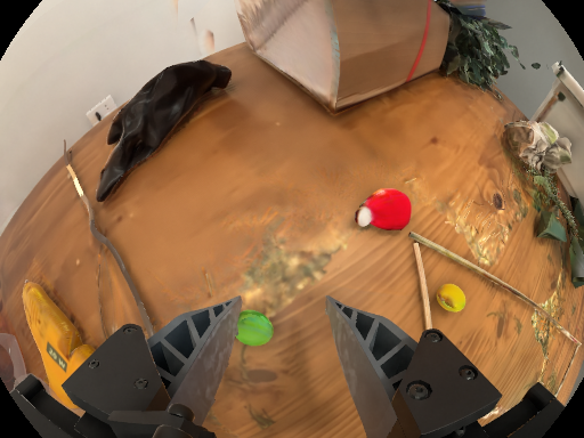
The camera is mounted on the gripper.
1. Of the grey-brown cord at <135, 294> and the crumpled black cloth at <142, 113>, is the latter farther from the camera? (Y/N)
Y
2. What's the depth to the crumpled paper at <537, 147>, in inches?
7.0 inches
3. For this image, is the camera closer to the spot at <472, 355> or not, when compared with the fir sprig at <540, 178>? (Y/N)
Y
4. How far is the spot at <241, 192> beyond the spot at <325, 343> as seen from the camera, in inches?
1.8 inches
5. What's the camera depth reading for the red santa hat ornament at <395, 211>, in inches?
6.7 inches
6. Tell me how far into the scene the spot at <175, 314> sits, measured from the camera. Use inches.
6.2 inches
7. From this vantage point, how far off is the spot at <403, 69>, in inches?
8.7 inches
